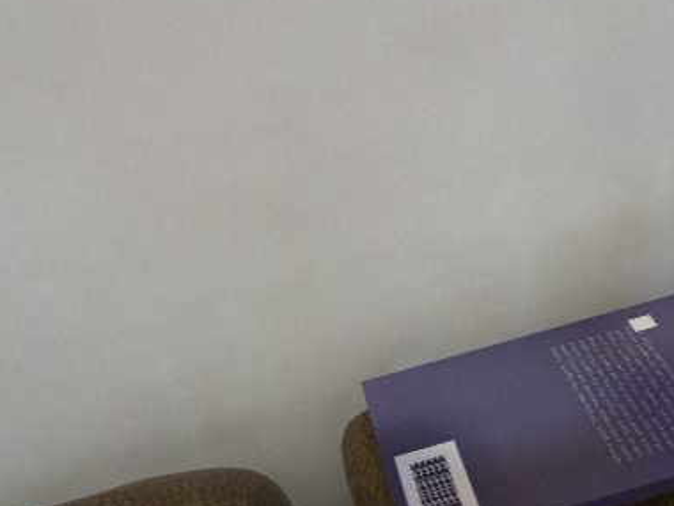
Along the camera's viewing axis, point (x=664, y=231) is 31.4 in out.
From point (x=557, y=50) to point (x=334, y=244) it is 8.4 in.
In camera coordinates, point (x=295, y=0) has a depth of 27.1 in.
